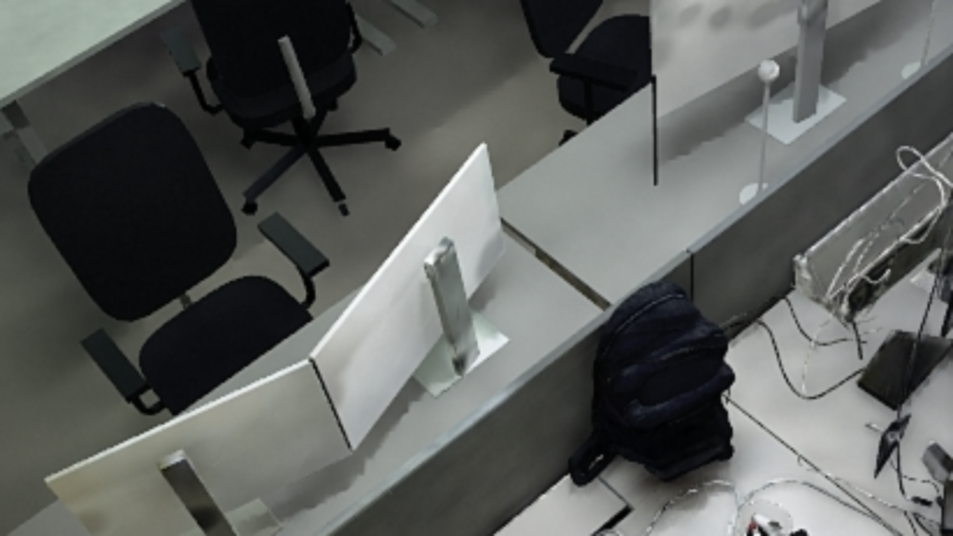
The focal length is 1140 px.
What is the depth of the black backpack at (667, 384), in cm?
230.5
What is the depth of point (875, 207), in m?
2.801
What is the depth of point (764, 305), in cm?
273.1
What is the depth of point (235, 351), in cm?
325.5
